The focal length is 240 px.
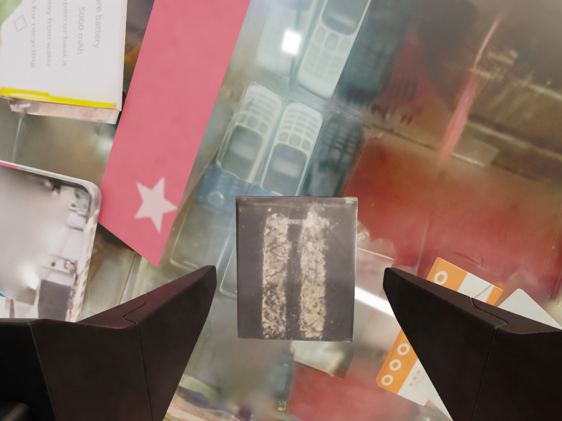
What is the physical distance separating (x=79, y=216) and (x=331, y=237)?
0.128 metres

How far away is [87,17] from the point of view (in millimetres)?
114

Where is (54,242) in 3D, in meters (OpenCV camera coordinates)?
(-0.117, 0.017, 0.123)

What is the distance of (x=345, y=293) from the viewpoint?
120mm

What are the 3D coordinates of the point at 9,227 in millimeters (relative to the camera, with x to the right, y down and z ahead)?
(-140, 9, 124)

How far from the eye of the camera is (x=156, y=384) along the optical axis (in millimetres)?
66

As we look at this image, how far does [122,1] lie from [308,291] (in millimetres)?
166

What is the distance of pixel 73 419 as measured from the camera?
4.3 cm

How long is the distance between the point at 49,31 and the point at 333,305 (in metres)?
0.193

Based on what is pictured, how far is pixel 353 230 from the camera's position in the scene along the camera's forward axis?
0.117 meters

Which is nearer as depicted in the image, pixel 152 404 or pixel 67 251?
pixel 152 404

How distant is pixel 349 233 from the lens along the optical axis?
11.8 centimetres

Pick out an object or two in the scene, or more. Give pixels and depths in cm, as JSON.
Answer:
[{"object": "dark grey phone battery", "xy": [293, 259], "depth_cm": 12.0}]

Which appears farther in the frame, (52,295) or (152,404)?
(52,295)

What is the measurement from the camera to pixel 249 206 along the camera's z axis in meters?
0.118

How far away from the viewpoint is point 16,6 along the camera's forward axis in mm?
114

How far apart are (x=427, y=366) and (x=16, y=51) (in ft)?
0.733
